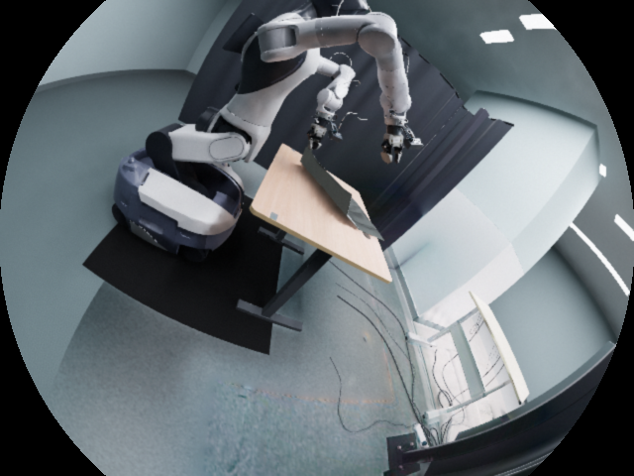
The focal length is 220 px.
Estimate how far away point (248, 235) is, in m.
1.423
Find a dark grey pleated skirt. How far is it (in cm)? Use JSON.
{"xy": [339, 194], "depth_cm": 86.8}
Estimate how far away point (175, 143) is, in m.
0.770
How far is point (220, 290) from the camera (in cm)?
101.7
